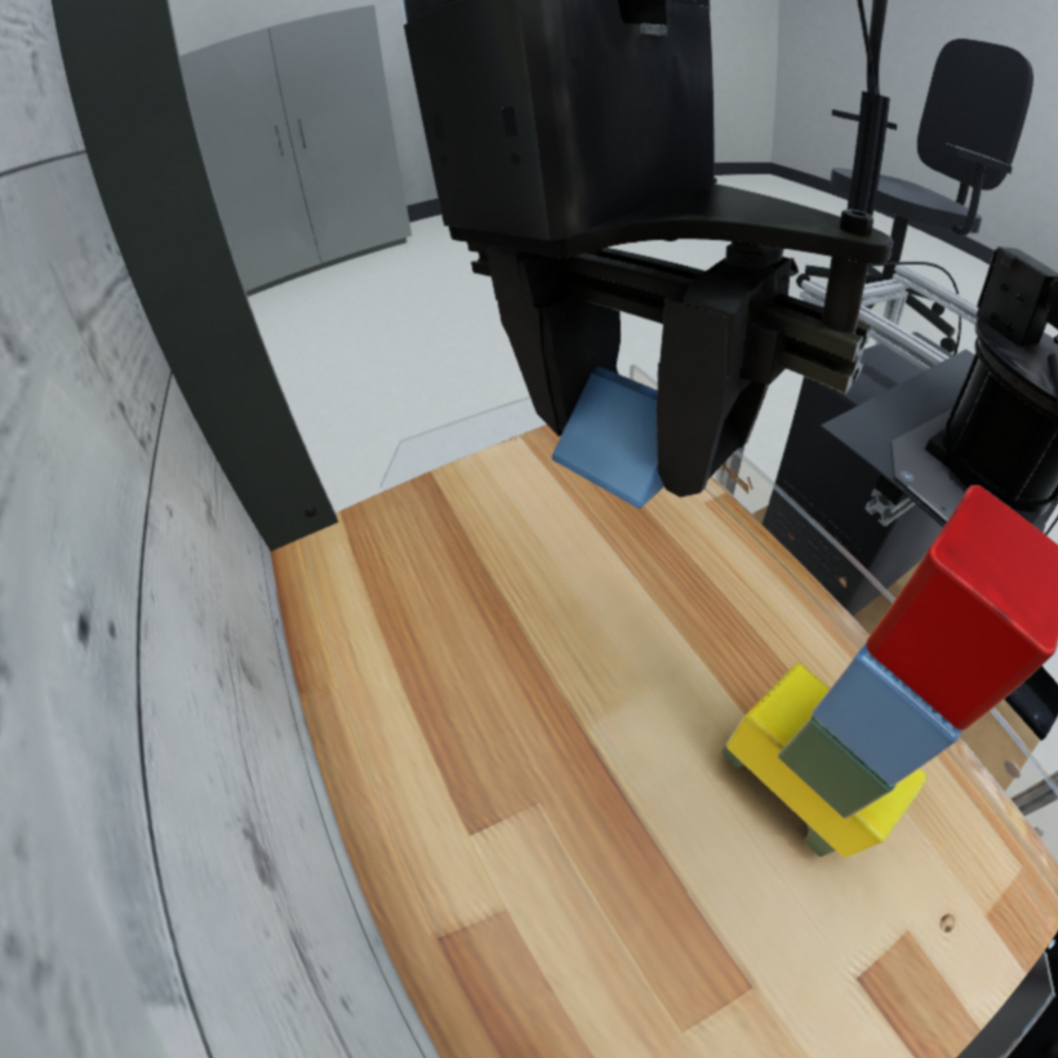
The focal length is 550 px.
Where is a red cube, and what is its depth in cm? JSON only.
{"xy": [1017, 585], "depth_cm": 6.7}
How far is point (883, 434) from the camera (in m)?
0.30
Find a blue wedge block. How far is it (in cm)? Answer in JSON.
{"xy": [619, 427], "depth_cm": 12.9}
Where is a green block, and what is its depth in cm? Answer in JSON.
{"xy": [843, 778], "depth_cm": 11.5}
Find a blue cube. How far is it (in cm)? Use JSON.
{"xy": [894, 746], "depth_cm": 9.5}
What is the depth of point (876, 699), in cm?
9.5
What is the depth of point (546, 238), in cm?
6.8
